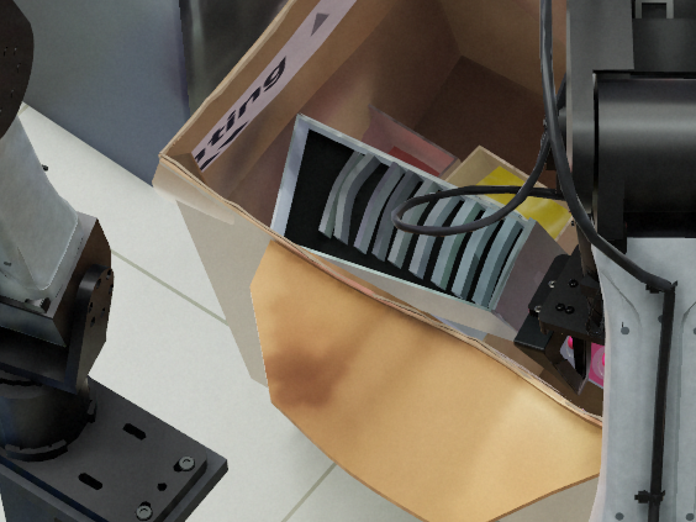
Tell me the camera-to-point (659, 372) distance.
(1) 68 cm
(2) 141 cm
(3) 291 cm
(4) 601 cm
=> 2
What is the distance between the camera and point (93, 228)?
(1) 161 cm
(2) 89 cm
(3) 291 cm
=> 1
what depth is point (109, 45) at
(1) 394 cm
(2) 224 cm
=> 2
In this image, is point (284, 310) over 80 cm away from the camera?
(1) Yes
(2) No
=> 1
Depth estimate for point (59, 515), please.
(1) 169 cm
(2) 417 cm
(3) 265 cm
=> 1
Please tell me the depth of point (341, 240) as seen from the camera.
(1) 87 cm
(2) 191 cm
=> 2
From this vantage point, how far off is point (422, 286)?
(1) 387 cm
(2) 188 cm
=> 2
